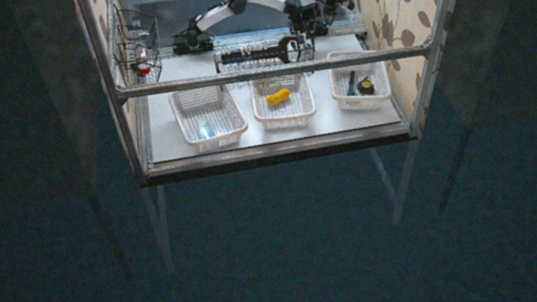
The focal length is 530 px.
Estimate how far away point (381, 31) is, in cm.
260.3
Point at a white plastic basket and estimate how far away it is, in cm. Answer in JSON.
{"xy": [223, 140], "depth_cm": 217.6}
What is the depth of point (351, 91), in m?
2.439
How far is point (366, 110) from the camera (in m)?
2.398
